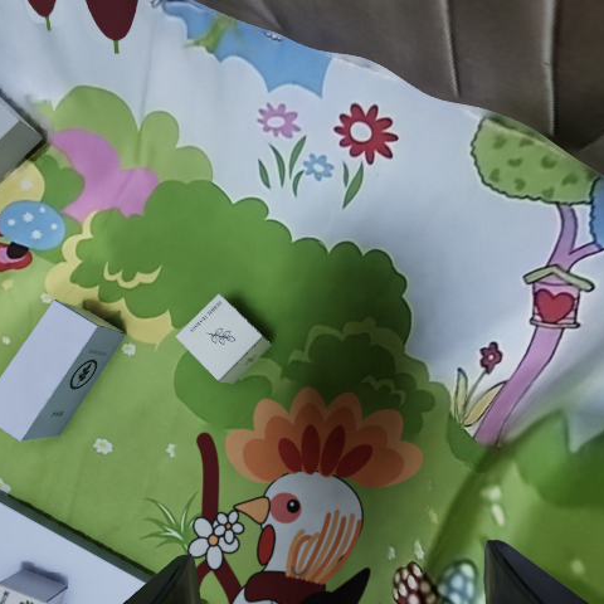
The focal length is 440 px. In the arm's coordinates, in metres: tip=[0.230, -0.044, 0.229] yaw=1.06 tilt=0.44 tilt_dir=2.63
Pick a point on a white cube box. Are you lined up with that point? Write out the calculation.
White cube box: at (233, 349)
Where the gripper would land: (334, 452)
Error right in the image: about -0.058 m
Error up in the image: about 0.068 m
Image right, in the arm's axes = (cos(yaw), sin(yaw)) = (cos(1.06), sin(1.06)) = (0.489, 0.872)
Image up, in the arm's axes = (-sin(yaw), cos(yaw)) = (-0.872, 0.489)
Move = error right * image right + error up * image up = -0.058 * (0.489, 0.872) + 0.068 * (-0.872, 0.489) = (-0.088, -0.017) m
New position = tip + move = (0.230, -0.044) + (-0.088, -0.017) = (0.142, -0.061) m
Length of the move = sqrt((-0.088)^2 + (-0.017)^2) = 0.090 m
Lined up (within 0.02 m)? 0.090 >= 0.02, so no
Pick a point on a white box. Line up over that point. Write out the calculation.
White box: at (25, 386)
Where the gripper would land: (334, 452)
Error right in the image: about -0.187 m
Error up in the image: about 0.053 m
Image right, in the arm's axes = (cos(yaw), sin(yaw)) = (cos(1.06), sin(1.06)) = (0.489, 0.872)
Image up, in the arm's axes = (-sin(yaw), cos(yaw)) = (-0.872, 0.489)
Move = error right * image right + error up * image up = -0.187 * (0.489, 0.872) + 0.053 * (-0.872, 0.489) = (-0.138, -0.137) m
New position = tip + move = (0.230, -0.044) + (-0.138, -0.137) = (0.092, -0.181) m
Length of the move = sqrt((-0.138)^2 + (-0.137)^2) = 0.194 m
Lined up before moving (within 0.02 m)? 0.194 >= 0.02, so no
